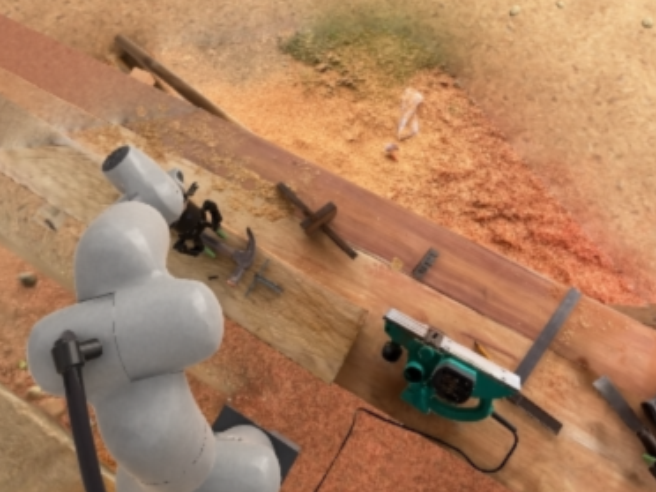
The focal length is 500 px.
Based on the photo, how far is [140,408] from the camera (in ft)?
1.836

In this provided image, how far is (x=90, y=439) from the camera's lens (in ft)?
1.684

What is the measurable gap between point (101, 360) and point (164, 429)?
10.4cm

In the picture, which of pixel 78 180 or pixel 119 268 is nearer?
pixel 119 268

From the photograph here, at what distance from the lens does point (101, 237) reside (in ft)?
1.931

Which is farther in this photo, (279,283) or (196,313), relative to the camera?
(279,283)

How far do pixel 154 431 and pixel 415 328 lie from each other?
0.660 meters

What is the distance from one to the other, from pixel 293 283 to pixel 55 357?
2.317 feet

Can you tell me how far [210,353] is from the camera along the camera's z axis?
1.941 ft

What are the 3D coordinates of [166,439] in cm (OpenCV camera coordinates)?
(-18.1, 21.7, 56.3)

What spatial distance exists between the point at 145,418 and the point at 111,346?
0.089 m

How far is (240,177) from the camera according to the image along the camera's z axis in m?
1.344

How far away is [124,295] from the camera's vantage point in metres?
0.576

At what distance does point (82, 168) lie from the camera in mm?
1310

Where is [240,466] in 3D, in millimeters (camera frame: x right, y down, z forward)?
(-132, 329, 758)

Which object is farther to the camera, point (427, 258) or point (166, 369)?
point (427, 258)

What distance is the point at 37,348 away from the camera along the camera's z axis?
21.37 inches
